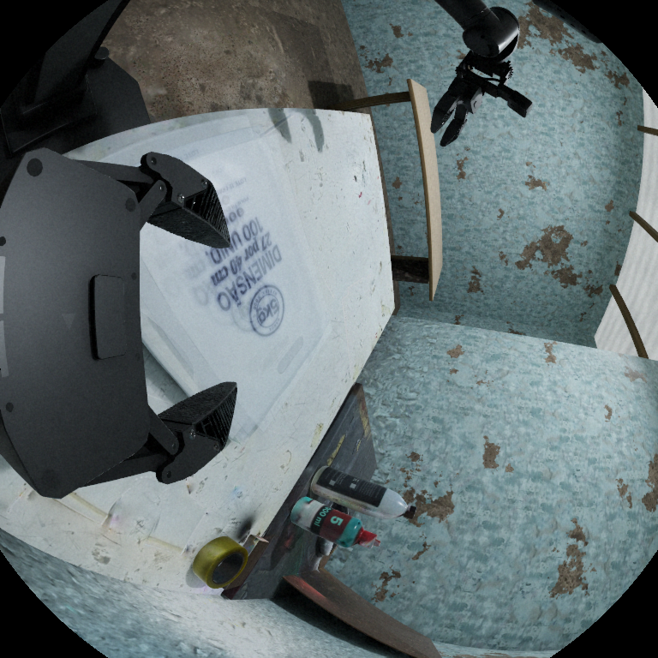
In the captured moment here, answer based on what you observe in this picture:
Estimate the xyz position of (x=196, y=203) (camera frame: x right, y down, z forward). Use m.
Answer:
(-0.070, -0.066, 0.122)

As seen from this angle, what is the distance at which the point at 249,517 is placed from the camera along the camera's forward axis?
486 millimetres

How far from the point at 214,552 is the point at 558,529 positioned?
1.50 meters

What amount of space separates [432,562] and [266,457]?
3.423 ft

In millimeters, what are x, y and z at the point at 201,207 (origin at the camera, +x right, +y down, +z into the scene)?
(-68, -64, 125)

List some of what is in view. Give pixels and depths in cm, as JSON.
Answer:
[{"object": "white printed bag", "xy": [206, 377], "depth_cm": 32.4}, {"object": "bottle", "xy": [329, 521], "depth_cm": 54.0}, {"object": "yellow tape roll", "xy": [208, 562], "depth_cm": 33.7}]

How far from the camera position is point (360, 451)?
38.65 inches

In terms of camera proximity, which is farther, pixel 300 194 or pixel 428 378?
pixel 428 378

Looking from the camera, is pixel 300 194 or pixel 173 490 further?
pixel 300 194

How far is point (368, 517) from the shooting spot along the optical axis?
3.652 ft

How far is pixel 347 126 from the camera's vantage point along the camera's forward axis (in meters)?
0.59

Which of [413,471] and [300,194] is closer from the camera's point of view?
[300,194]

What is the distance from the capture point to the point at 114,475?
0.208ft

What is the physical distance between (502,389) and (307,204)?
1658 mm

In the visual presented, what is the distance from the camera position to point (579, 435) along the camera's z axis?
1.05 meters

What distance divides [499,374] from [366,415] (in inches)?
47.32

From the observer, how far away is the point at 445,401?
5.096 ft

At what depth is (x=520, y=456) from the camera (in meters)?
1.13
